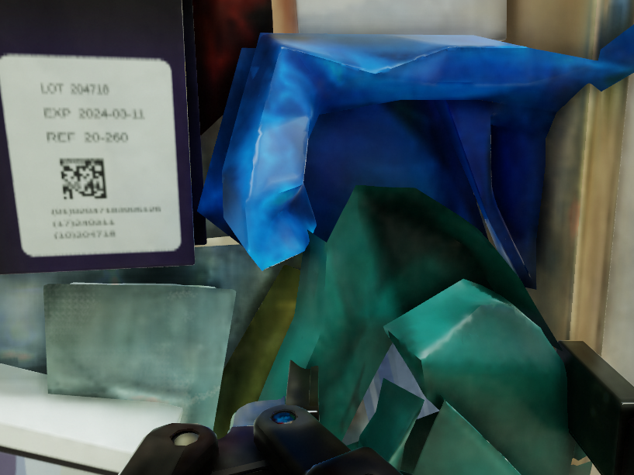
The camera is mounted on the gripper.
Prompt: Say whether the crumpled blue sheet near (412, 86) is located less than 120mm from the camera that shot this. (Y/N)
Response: N.

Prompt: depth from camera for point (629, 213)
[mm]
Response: 172mm.

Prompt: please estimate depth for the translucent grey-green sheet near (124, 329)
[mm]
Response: 183mm.

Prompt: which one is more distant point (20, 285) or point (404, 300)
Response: Point (20, 285).

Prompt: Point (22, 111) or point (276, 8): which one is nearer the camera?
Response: Point (22, 111).

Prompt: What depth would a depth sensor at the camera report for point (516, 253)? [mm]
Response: 188mm.

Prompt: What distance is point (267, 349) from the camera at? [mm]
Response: 214mm.

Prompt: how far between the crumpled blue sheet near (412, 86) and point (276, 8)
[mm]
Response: 69mm.

